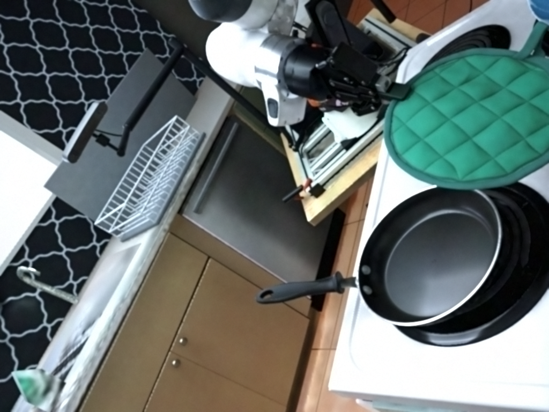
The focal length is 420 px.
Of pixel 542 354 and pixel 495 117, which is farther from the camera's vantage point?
pixel 495 117

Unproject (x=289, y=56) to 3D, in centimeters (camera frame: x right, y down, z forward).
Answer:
(2.1, -21.4, 59.8)

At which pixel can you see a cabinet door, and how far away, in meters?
(257, 338), 1.743 meters

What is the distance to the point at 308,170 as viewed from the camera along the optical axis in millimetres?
1296

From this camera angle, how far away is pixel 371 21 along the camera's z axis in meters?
1.60

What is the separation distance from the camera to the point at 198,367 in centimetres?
154.7

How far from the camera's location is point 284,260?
6.445 feet

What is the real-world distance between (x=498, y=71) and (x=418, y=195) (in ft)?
0.63

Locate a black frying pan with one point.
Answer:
(412, 250)

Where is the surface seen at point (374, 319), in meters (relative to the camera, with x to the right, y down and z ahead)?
(0.141, 0.160, 0.592)

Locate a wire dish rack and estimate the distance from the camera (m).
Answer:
(134, 188), 1.631 m

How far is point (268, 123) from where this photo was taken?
170.6 cm

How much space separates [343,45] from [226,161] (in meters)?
1.41

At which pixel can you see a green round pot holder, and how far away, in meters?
(459, 112), 0.471 meters

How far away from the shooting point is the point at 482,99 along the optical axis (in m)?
0.47

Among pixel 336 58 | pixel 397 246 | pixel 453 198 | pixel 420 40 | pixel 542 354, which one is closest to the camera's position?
pixel 542 354

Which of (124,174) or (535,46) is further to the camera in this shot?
(124,174)

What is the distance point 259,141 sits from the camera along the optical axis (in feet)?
6.75

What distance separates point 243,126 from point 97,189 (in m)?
0.76

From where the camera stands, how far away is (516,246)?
1.581 ft

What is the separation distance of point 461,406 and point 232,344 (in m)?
1.31
